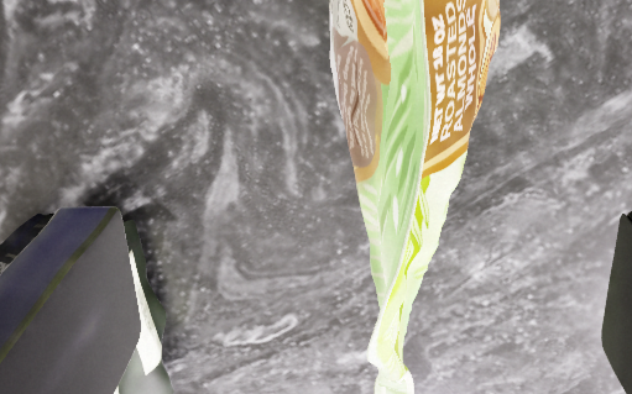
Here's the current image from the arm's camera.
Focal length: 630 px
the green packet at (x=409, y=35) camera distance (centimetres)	10.7
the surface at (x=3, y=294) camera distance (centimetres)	6.7
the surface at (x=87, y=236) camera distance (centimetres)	7.6
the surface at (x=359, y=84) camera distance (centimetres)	18.5
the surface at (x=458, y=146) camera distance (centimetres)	19.1
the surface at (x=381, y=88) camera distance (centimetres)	16.6
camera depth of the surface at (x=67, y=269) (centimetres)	7.0
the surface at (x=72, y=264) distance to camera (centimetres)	7.1
